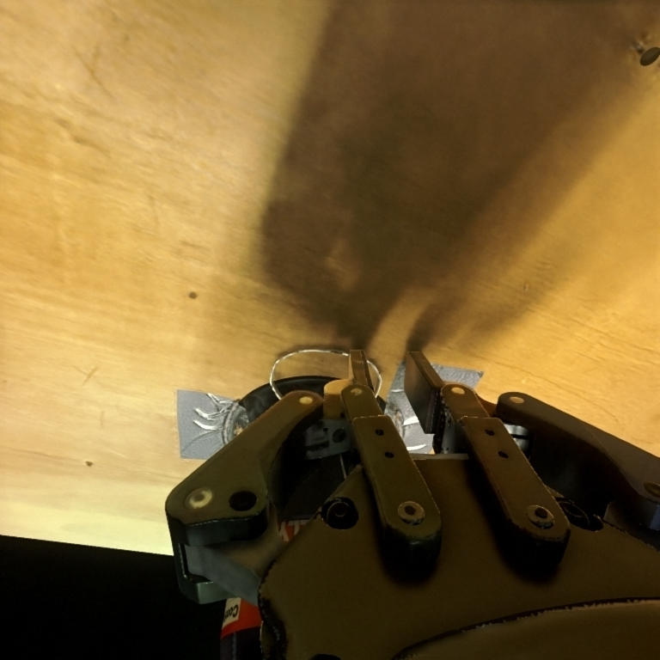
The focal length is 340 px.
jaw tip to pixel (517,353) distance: 7.3 cm
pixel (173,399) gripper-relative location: 11.6 cm left, 2.8 cm down, 2.0 cm forward
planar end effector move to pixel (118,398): 14.6 cm left, 2.6 cm down
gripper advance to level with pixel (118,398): 2.0 cm
